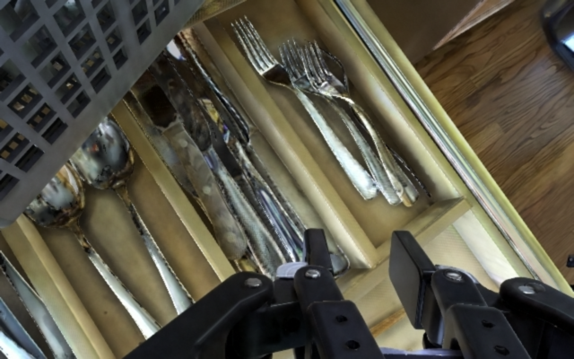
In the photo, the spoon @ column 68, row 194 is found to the left of the gripper.
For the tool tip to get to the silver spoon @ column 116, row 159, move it 15.6 cm left, 0.8 cm up and 13.3 cm forward.
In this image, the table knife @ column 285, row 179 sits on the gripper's left.
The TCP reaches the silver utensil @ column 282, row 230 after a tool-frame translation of 3.3 cm left, 4.5 cm down and 12.5 cm forward.
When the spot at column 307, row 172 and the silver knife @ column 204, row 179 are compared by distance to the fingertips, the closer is the spot at column 307, row 172.
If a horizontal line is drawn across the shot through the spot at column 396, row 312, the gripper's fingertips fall above it.
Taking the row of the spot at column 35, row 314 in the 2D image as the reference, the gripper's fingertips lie above it.
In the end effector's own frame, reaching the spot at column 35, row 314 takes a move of 19.1 cm left, 7.9 cm down and 6.8 cm forward.
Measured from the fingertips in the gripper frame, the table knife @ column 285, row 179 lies 3.1 cm left, 1.2 cm down and 14.8 cm forward.
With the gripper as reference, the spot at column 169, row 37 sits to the left.
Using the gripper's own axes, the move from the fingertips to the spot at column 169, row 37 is 8.9 cm left, 8.8 cm up and 6.1 cm forward.
